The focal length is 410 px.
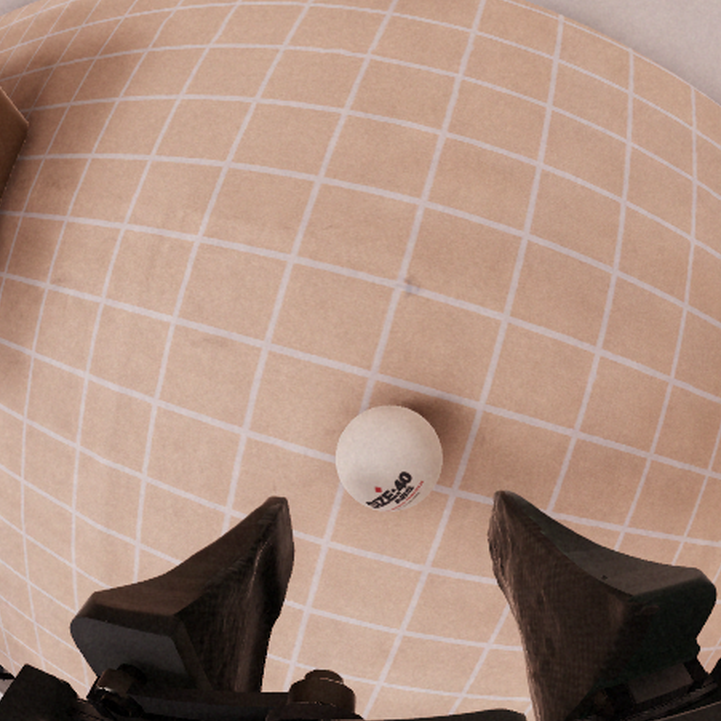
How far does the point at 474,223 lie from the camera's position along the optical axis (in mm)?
168

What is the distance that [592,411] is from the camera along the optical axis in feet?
0.539

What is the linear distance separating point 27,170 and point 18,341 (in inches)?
4.51

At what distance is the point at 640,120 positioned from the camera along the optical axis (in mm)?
163

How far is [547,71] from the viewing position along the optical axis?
16.6 centimetres

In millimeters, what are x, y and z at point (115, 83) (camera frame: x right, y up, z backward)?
(-153, 175, -182)

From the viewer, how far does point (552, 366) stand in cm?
16.5

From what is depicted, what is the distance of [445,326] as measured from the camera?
16.9cm

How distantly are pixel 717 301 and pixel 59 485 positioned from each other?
380 mm

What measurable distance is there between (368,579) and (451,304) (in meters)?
0.130

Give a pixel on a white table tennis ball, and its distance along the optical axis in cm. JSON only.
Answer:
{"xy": [397, 464], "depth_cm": 13.0}

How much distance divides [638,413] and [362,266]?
0.484 ft

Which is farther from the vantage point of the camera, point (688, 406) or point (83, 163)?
point (83, 163)

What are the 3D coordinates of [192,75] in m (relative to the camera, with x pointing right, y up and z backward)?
(-0.096, 0.162, -0.179)

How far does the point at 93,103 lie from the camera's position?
0.183 m

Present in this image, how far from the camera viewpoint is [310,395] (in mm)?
172
